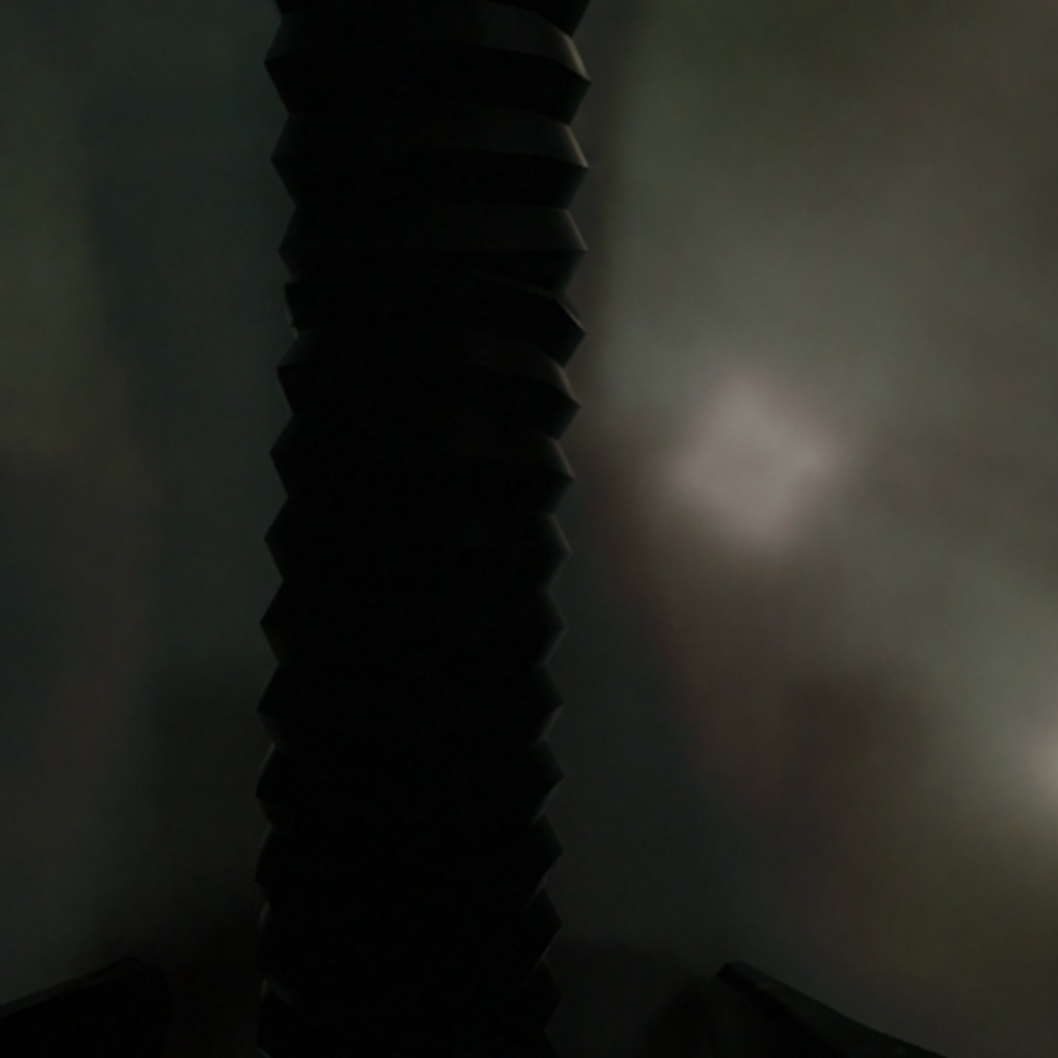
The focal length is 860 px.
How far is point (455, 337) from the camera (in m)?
0.088
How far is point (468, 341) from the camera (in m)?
0.089
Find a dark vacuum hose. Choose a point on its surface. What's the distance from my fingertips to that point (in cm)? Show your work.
Where the fingertips would meet: pixel (429, 955), depth: about 12.3 cm
Dark vacuum hose: pixel (385, 519), depth: about 8.8 cm
Ahead = object depth - fingertip depth = 8.8 - 12.3 = -3.5 cm
Right of the fingertips: about 0.0 cm
Down from the fingertips: about -6.1 cm
Distance = sqrt(ahead^2 + right^2 + down^2) = sqrt((-3.5)^2 + 0.0^2 + (-6.1)^2) = 7.0 cm
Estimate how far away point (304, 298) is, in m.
0.094
